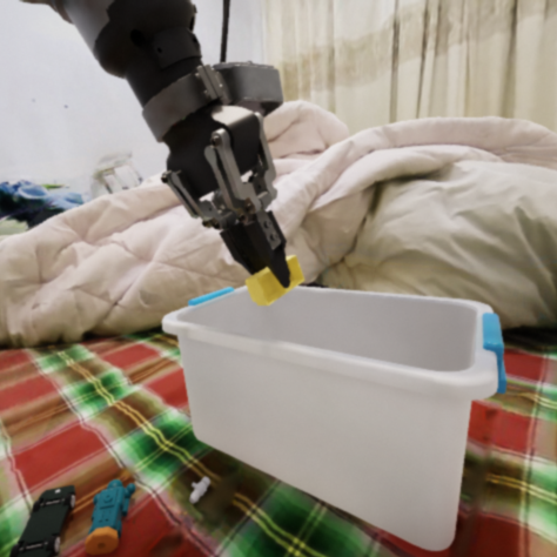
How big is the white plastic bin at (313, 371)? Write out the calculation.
Real size ~ 23.0 cm
Opposite edges: (162, 324), (467, 431)
Size in the image = sqrt((467 - 162)**2 + (431 - 324)**2) = 323 px
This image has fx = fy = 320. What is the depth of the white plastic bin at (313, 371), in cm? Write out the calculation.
Distance = focal length * real size / size in the image = 320 * 23.0 / 323 = 22.8 cm
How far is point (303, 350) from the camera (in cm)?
21.5
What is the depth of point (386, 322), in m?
0.338
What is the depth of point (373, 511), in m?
0.224
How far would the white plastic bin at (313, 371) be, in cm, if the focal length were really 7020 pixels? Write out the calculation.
Distance = focal length * real size / size in the image = 7020 * 23.0 / 323 = 499.9 cm
